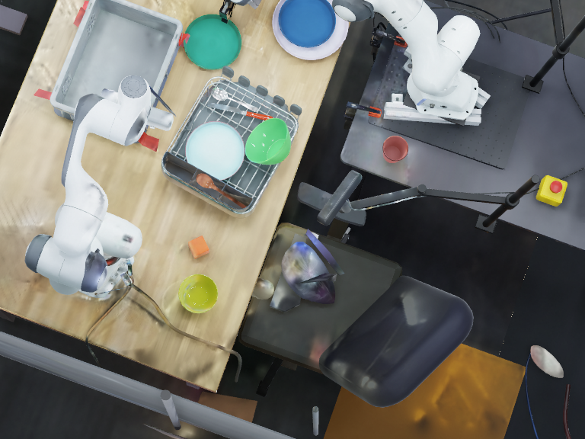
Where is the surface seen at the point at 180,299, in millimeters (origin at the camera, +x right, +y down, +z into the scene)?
(-340, 245, 4338)

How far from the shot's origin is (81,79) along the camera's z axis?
14.728 ft

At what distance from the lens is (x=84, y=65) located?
4.50 m

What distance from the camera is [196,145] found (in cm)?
440.6

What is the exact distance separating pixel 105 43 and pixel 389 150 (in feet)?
3.16

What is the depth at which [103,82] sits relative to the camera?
14.738 ft

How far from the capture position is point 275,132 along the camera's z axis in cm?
439.0

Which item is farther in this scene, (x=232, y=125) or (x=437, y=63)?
(x=232, y=125)

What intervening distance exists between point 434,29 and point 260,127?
0.67 meters

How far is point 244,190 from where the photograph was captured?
14.476ft

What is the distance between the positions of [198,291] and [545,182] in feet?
3.70

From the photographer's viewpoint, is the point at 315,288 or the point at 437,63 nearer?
the point at 437,63

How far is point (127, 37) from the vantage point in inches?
178.11

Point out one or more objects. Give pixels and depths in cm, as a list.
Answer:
- yellow green bowl (193, 295): 438.8 cm
- green plate (208, 46): 453.5 cm
- stop button (548, 186): 441.4 cm

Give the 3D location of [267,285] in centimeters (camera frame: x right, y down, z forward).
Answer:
(-8.0, 21.3, 458.7)

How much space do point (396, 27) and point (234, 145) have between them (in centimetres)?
68.9

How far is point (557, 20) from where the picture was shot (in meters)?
4.16
